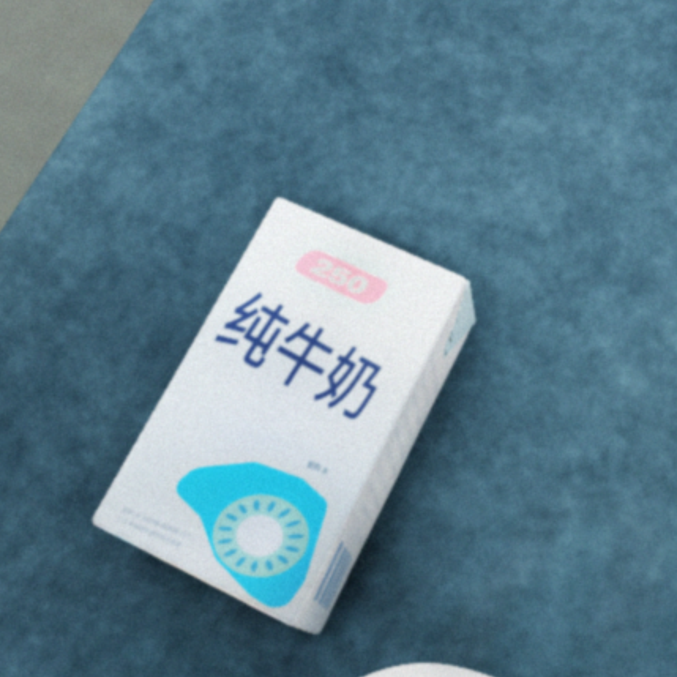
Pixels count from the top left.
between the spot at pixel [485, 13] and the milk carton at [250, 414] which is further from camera the spot at pixel [485, 13]
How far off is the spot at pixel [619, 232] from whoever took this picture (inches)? 15.2 in
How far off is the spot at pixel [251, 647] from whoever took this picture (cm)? 36.8 cm
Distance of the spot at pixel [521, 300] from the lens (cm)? 38.6 cm
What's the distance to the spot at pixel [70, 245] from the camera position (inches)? 16.4 in
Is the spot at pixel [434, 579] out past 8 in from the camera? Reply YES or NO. YES
